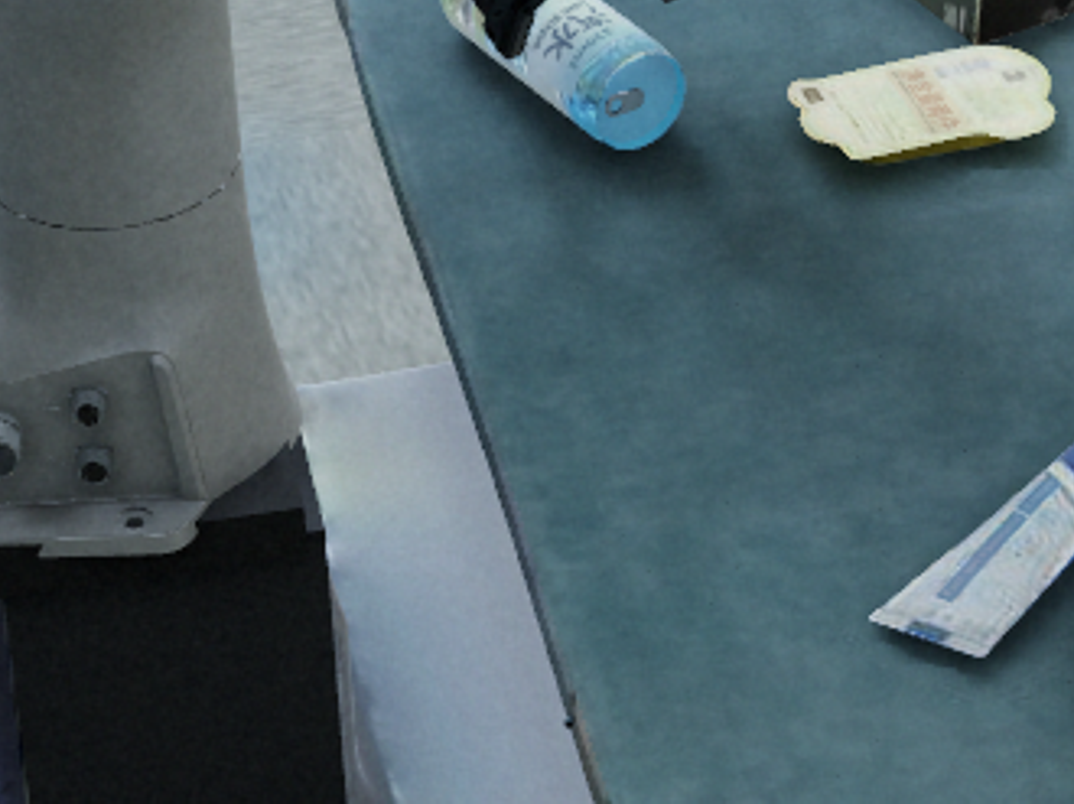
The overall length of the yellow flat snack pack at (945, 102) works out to 0.13 metres.
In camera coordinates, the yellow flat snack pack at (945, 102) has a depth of 2.30 metres.
